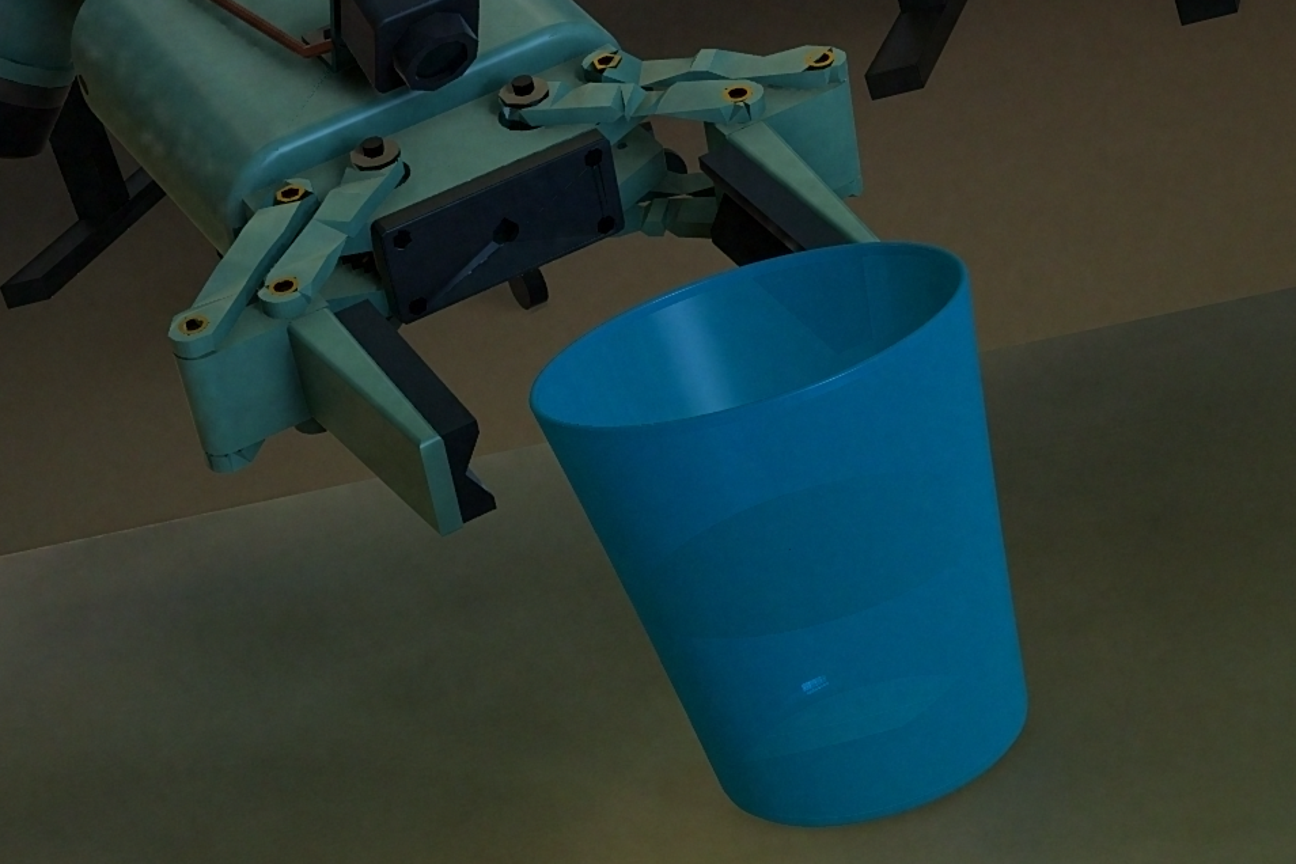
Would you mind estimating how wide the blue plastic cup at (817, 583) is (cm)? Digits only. 6.6
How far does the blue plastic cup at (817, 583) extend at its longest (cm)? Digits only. 10.5
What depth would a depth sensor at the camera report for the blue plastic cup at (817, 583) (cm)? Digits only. 51.3
